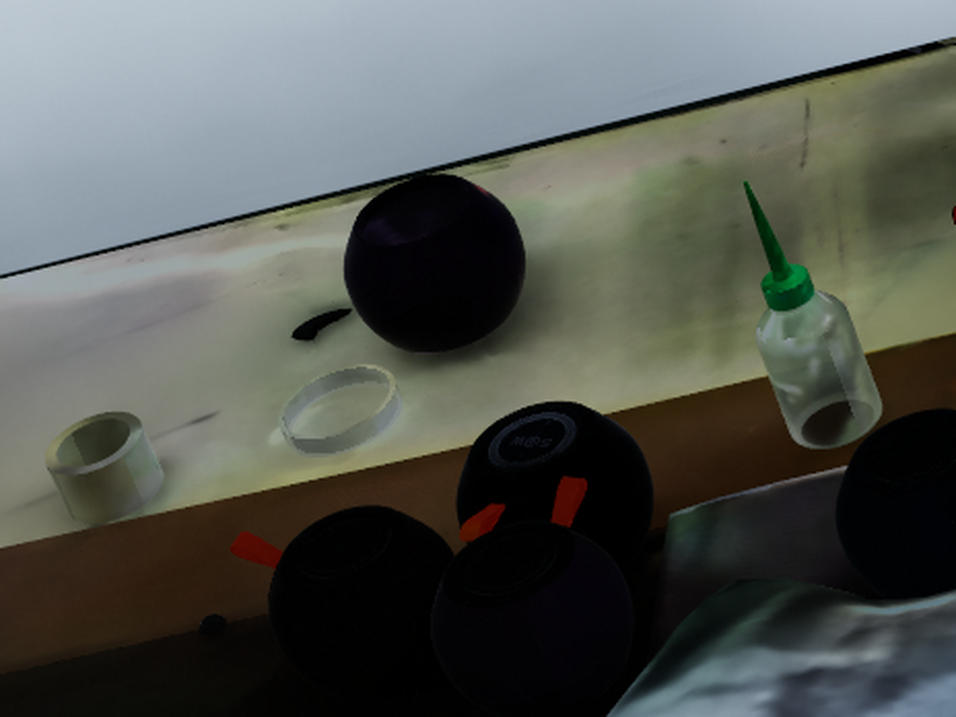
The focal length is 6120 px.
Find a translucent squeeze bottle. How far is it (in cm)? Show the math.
Position in the image: (833, 394)
Endpoints: (772, 388), (864, 354)
Apparent size = sqrt((864 - 772)^2 + (388 - 354)^2) = 98 px
True size: about 6.6 cm
Depth = focal length * true size / apparent size = 6120 * 6.6 / 98 = 412.2 cm
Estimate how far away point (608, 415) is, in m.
4.262
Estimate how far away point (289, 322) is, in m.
4.547
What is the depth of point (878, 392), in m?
4.162
